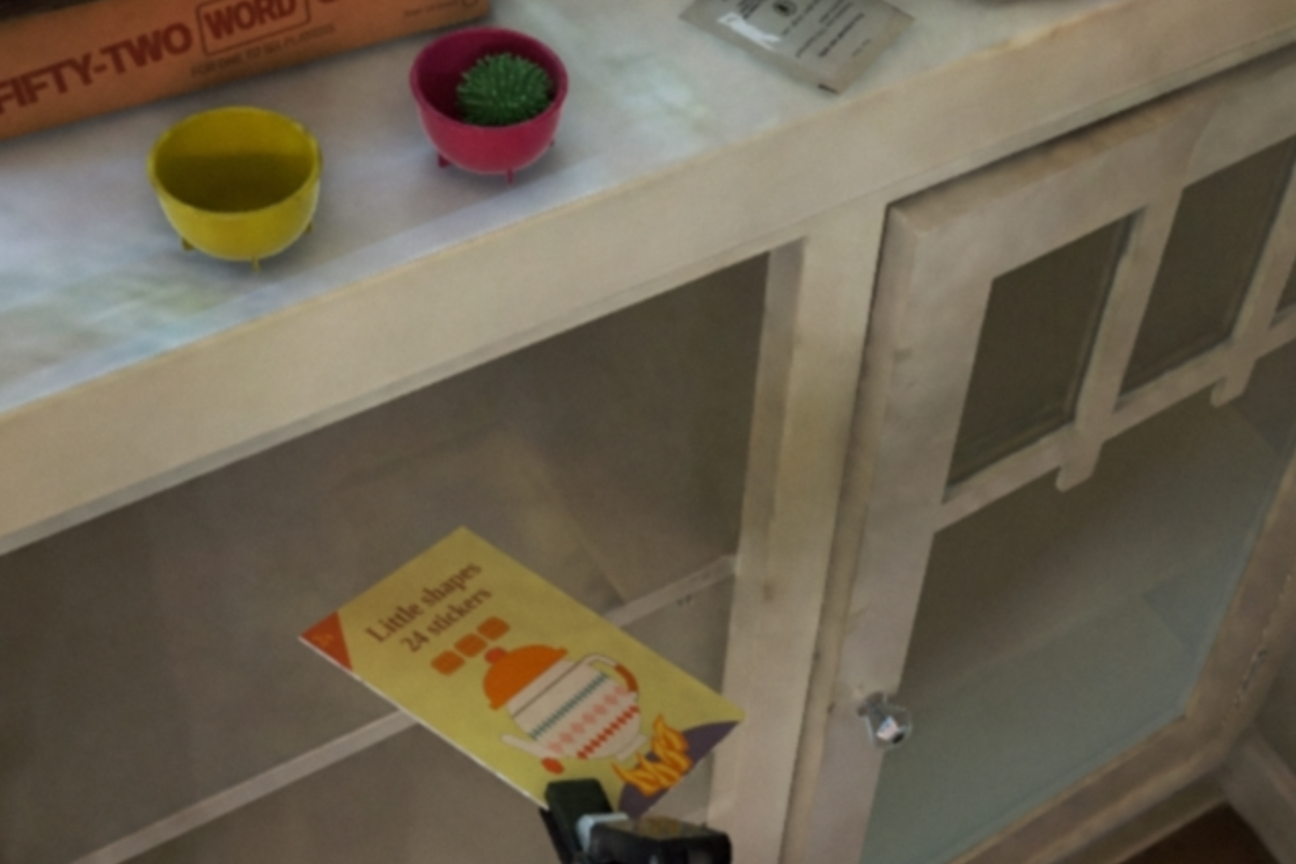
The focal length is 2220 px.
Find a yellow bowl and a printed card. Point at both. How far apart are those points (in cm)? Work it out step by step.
Yellow bowl: at (216, 162), depth ~ 83.0 cm
Printed card: at (465, 611), depth ~ 89.2 cm
Difference in the image plane ~ 18.7 cm
Depth difference = 89.2 - 83.0 = 6.2 cm
Straight-line distance = sqrt(difference in the image plane**2 + depth difference**2) = sqrt(18.7**2 + 6.2**2) = 19.7 cm
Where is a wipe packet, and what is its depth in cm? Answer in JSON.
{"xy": [826, 35], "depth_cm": 93.7}
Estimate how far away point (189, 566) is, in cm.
119.5
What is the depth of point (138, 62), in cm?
84.4
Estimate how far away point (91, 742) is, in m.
1.124
